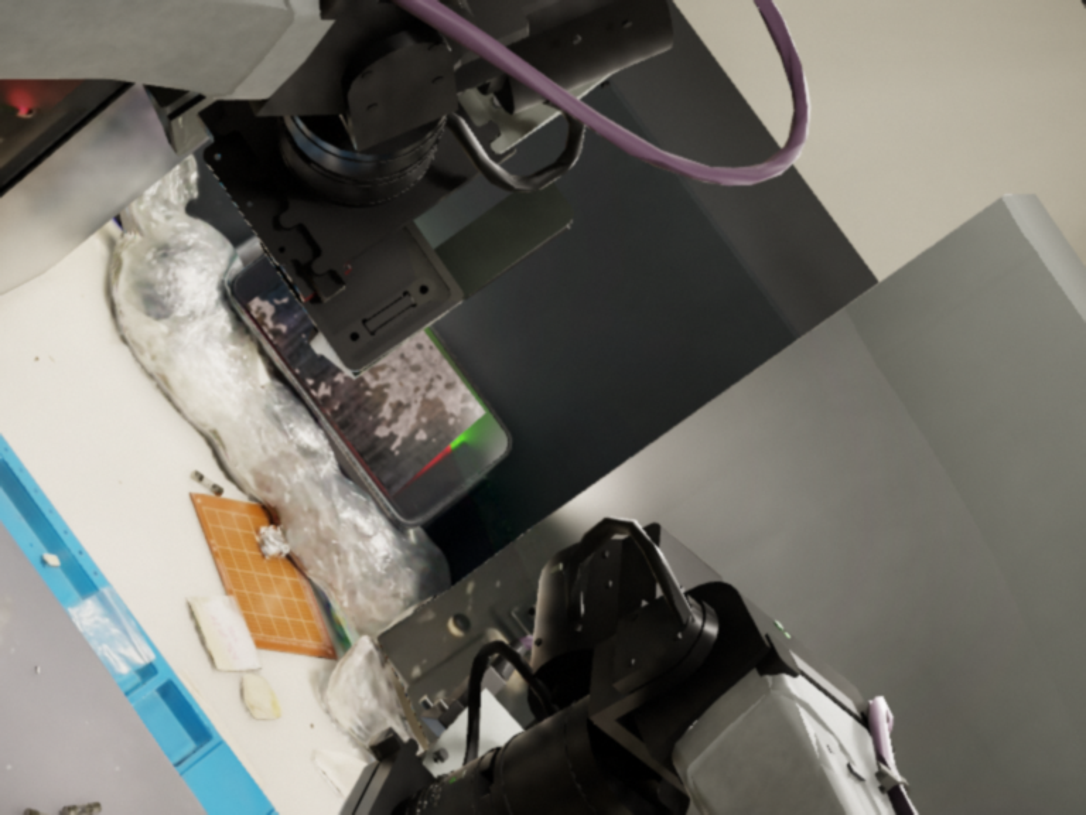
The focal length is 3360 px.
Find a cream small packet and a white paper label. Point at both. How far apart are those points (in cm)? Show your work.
Cream small packet: pixel (259, 709), depth ≈ 164.2 cm
White paper label: pixel (226, 627), depth ≈ 165.7 cm
Difference in the image plane ≈ 4.3 cm
Depth difference = 165.7 - 164.2 = 1.5 cm
Straight-line distance = sqrt(difference in the image plane^2 + depth difference^2) = sqrt(4.3^2 + 1.5^2) = 4.6 cm
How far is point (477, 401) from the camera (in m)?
1.760
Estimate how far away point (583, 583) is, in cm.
124.9
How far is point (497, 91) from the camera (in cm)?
112.5
